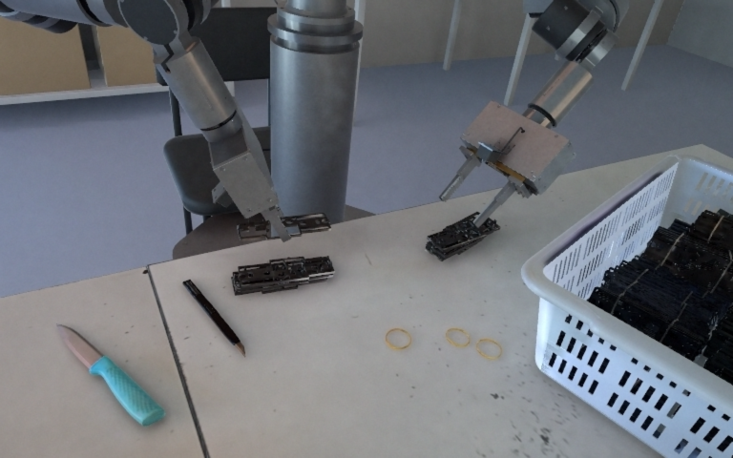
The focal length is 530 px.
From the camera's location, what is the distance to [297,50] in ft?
2.908

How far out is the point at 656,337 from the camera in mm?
607

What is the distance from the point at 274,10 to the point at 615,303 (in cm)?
127.4

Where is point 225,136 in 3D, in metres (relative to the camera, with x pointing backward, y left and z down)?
(-0.578, 0.154, -0.101)

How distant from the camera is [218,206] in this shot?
4.417ft

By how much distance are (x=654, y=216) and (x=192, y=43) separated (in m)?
0.695

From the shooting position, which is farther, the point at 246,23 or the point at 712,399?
the point at 246,23

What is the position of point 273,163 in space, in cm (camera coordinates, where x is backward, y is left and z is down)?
(-104.0, 18.4, -12.9)

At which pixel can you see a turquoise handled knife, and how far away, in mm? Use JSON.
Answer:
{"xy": [131, 389], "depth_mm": 520}

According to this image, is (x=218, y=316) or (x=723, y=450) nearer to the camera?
(x=723, y=450)

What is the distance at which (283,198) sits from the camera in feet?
3.464

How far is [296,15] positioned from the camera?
2.815 ft

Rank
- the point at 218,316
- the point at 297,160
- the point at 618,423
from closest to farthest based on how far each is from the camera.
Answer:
the point at 618,423, the point at 218,316, the point at 297,160

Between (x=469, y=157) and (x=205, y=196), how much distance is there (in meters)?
0.794

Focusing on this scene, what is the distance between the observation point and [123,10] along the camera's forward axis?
502mm

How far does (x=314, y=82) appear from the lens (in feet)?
2.965

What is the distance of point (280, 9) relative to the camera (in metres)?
0.880

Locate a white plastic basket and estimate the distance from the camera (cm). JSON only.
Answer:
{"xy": [666, 187], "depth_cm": 80.1}

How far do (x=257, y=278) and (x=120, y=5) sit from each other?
33.6 centimetres
